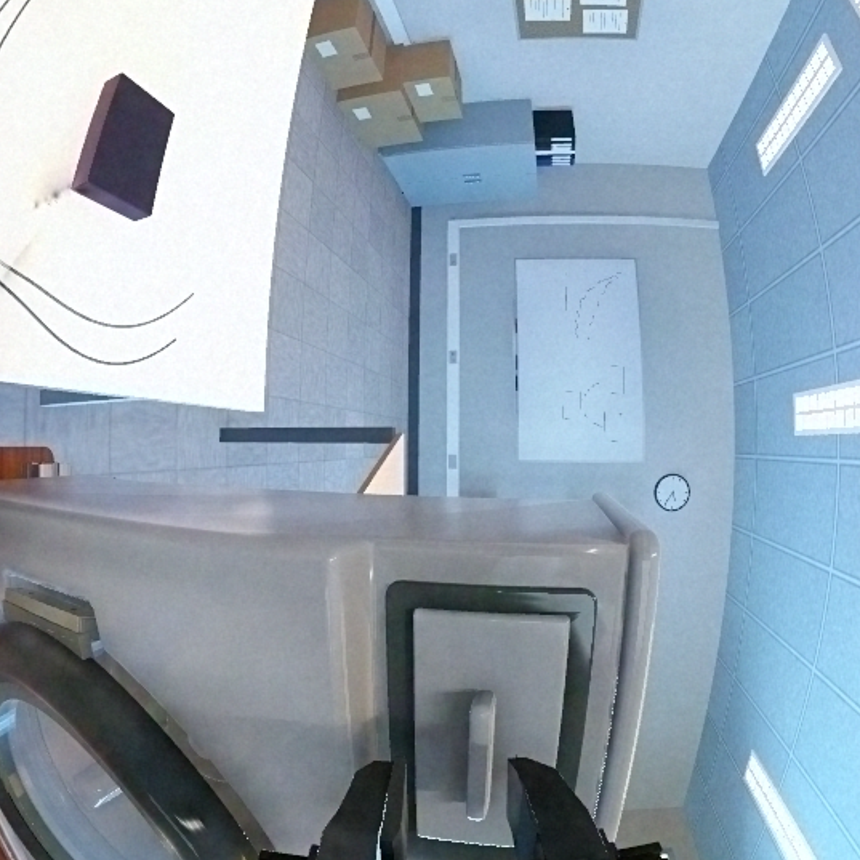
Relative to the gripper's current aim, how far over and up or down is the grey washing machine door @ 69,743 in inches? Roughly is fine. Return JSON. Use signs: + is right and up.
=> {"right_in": -8, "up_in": -2}
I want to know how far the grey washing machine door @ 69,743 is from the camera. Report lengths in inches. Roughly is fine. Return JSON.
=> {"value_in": 7}
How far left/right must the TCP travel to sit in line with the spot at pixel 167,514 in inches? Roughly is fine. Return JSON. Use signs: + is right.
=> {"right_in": -5}
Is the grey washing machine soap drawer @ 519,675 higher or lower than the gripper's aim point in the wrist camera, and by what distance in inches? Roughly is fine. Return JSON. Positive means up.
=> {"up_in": 1}
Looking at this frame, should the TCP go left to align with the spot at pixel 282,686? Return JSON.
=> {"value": true}
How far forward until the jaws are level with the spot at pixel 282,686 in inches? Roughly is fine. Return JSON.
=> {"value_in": 1}
